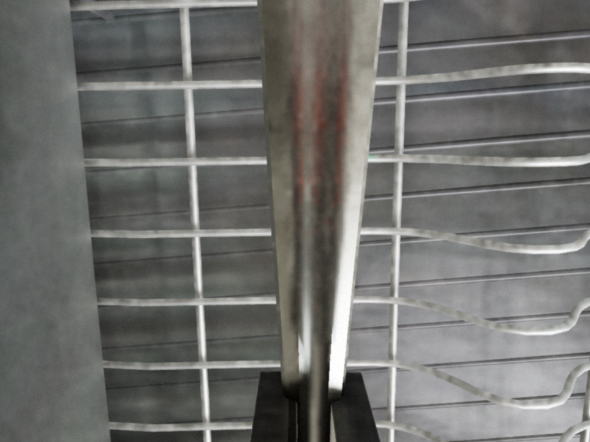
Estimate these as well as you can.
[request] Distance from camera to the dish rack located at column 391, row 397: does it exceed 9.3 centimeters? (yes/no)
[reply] Yes
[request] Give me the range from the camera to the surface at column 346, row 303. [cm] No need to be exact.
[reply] Roughly 7 centimeters
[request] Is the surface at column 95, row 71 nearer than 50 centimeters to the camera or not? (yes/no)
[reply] Yes
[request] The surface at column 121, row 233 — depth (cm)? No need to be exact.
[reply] Roughly 19 centimeters
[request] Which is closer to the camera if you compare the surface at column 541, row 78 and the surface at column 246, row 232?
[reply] The surface at column 246, row 232
